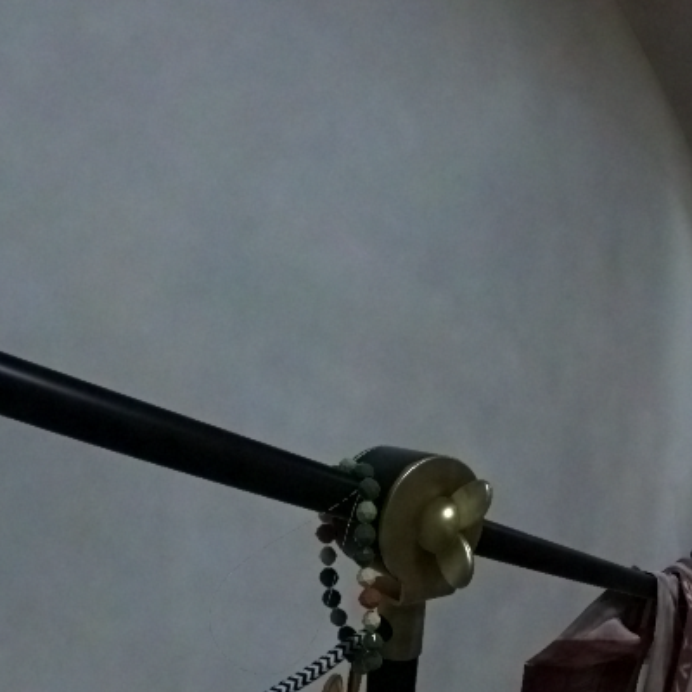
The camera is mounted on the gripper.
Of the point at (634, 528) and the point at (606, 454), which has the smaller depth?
The point at (606, 454)
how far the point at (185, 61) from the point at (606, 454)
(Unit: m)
~0.967 m
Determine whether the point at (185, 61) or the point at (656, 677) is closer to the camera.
The point at (656, 677)
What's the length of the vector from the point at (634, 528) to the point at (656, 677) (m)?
~1.085 m
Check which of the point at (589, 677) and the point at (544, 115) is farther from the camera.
The point at (544, 115)
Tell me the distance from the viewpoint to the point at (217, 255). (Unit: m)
~0.372 m
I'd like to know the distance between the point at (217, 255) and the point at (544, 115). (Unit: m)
~0.665 m
